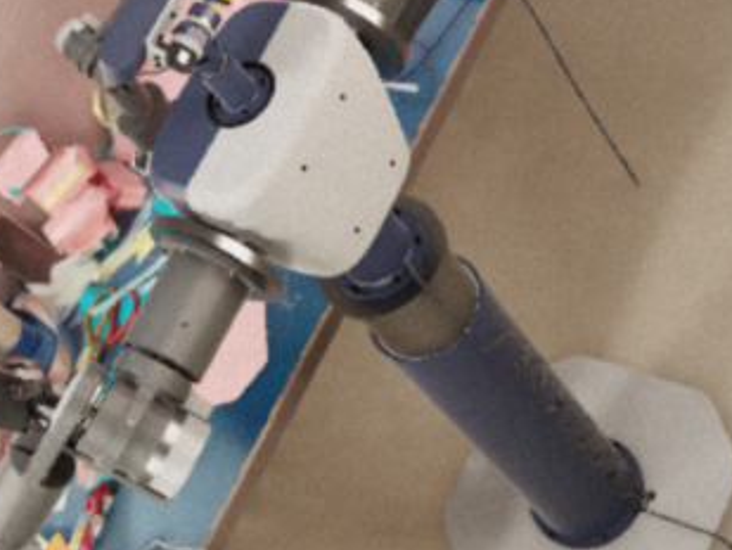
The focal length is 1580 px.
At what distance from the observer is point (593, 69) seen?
332.1cm

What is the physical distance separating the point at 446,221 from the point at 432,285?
1235 mm

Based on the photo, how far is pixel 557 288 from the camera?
3.10m

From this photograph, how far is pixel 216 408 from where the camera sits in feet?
7.79

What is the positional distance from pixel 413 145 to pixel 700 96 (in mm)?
952

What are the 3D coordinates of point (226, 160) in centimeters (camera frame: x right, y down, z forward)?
(-15.7, -12.9, 177.4)

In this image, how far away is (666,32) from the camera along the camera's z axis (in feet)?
10.78

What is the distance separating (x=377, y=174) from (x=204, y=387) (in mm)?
622

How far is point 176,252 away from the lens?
182.0 centimetres

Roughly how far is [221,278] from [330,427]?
55.66 inches

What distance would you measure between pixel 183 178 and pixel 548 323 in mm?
1419

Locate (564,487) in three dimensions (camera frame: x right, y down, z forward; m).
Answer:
(0.327, 0.348, 2.592)

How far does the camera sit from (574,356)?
2966 mm

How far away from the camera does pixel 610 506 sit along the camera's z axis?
2712mm

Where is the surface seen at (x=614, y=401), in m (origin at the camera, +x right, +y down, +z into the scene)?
(0.455, 0.232, 2.887)

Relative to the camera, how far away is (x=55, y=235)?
99.84 inches

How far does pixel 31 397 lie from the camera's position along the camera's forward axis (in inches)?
89.37
